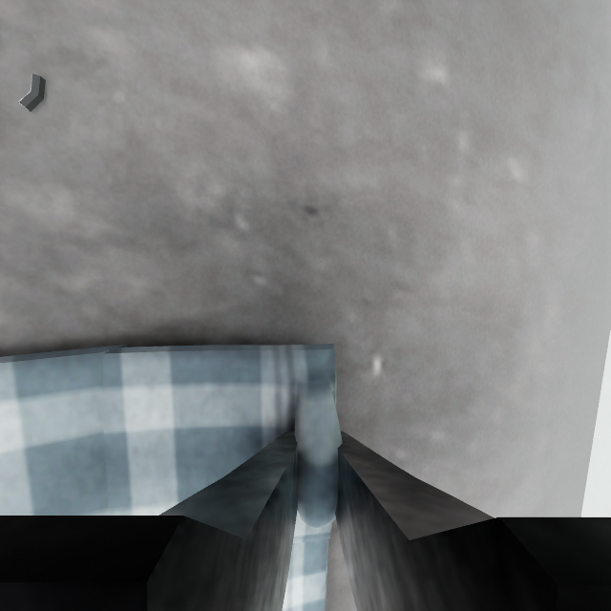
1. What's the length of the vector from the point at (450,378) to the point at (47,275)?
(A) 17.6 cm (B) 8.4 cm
A
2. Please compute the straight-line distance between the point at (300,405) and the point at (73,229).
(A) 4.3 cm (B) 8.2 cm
B
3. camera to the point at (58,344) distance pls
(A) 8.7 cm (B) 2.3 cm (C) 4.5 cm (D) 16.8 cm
A
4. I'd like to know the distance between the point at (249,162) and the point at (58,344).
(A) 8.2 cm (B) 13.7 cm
A
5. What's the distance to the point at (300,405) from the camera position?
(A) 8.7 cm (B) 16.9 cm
A
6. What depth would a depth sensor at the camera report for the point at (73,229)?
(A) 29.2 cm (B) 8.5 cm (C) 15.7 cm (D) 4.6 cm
B
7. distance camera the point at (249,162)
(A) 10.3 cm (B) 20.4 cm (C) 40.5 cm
A
